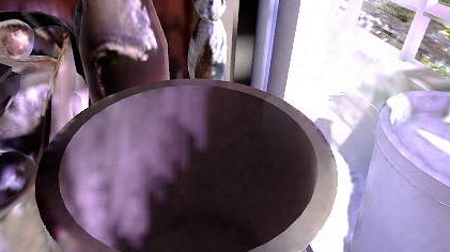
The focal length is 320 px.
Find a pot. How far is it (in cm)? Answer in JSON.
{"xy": [112, 192], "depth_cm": 28.3}
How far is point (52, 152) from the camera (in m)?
0.201
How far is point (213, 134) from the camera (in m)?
0.308
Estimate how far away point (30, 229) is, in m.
0.216
